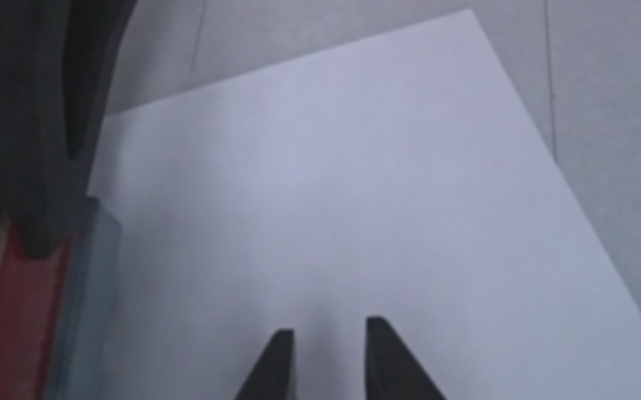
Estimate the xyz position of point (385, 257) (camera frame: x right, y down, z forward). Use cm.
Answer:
(1.5, 1.2, 14.9)

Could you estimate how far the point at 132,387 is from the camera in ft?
0.461

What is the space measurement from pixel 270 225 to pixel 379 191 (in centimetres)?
2.6

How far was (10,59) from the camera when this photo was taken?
0.077 m

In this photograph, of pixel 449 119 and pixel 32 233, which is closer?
pixel 32 233

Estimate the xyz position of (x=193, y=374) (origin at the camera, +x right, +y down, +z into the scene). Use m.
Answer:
(-0.026, 0.035, 0.141)

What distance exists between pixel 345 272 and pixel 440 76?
2.20 inches

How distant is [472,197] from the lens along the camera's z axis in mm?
154

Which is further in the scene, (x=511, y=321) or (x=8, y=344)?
(x=511, y=321)

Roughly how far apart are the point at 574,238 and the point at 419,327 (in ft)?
0.134

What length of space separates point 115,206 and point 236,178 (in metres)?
0.028

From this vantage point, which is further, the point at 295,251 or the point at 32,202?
the point at 295,251

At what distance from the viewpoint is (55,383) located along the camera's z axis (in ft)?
0.381

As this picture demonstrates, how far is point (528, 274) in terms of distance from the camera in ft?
0.485

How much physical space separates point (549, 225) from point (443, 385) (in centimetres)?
4.4

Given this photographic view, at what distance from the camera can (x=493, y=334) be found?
14.3 centimetres

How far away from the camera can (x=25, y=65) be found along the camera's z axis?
0.078 meters

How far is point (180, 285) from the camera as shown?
0.148m

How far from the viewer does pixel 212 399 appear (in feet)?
0.457

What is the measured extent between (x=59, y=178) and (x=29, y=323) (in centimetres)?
2.3

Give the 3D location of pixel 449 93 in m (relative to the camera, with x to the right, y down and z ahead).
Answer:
(0.032, -0.027, 0.164)
